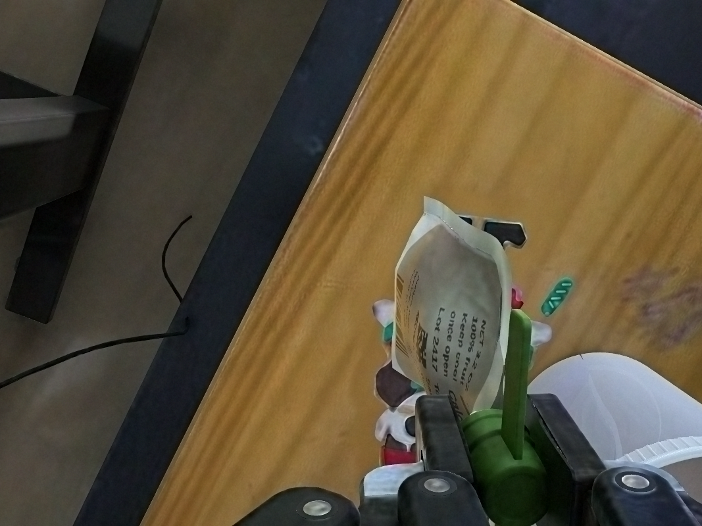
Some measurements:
| the surface at <686, 334> observed depth | 39.4 cm |
| sensor-to-surface at <527, 485> distance | 14.2 cm |
| foreground pick, the surface at <380, 171> vs the surface at <289, 141> | The surface at <380, 171> |
| more distant of the surface at <8, 359> / the surface at <83, 141> | The surface at <8, 359> |
| camera range to the surface at <234, 474> | 41.2 cm |
| d(the surface at <83, 141>, the surface at <527, 485>) | 107.1 cm |
